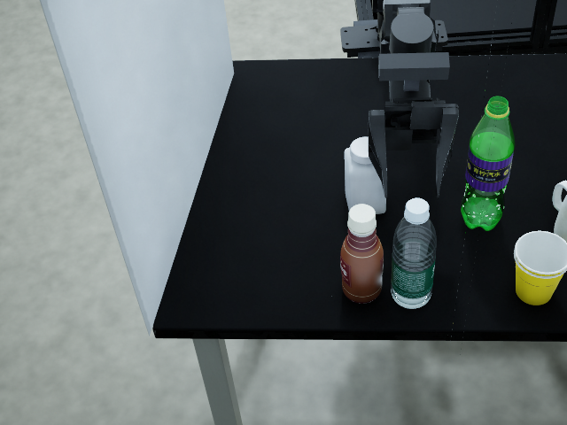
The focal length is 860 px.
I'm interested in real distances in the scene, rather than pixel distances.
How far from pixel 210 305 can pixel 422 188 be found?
0.39 metres

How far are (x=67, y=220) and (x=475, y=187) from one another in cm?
147.0

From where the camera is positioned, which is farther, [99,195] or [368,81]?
[99,195]

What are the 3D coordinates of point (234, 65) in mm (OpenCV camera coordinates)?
(-93, -276, 1611)

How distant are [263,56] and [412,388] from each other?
1323 mm

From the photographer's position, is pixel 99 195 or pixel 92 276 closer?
pixel 92 276

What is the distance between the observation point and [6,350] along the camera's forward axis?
212.0 centimetres

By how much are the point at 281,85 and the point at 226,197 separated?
11.42 inches

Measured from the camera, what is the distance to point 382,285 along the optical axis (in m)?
1.24

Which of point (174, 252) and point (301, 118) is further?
point (301, 118)

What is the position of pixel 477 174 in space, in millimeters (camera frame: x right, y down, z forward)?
(273, -53, 1207)

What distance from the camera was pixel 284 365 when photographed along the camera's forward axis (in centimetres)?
203.6

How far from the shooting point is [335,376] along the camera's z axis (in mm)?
2006

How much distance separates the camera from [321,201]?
136.2cm

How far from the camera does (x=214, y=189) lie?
139.7 centimetres

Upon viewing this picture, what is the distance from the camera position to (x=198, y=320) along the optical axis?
4.009 feet

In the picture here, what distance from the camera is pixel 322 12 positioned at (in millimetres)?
2988

